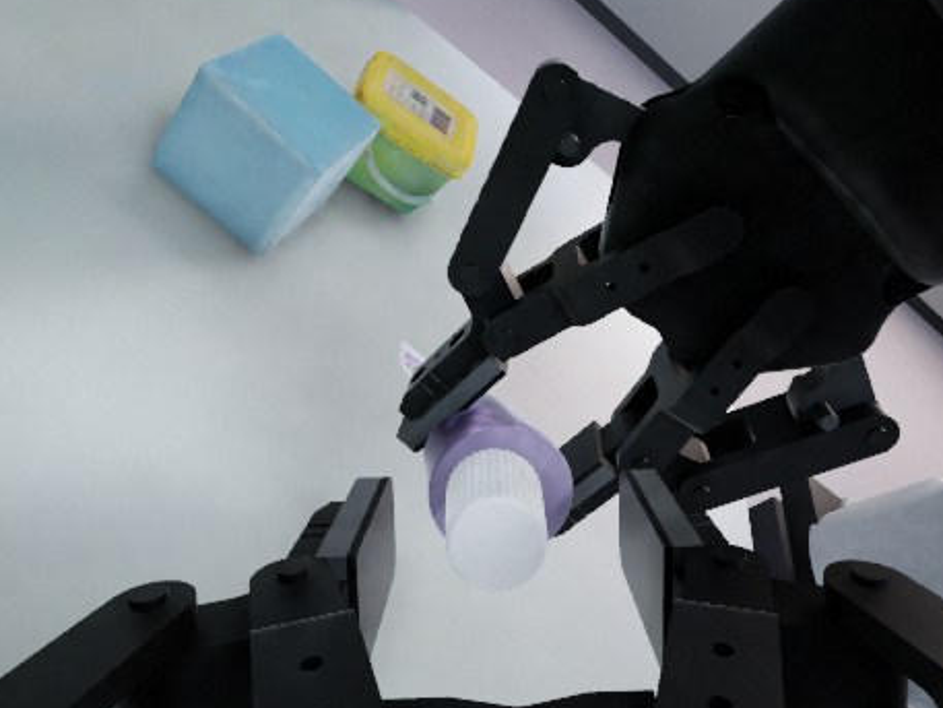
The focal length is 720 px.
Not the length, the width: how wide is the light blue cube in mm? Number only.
88
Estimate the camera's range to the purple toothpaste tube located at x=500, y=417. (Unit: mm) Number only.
183
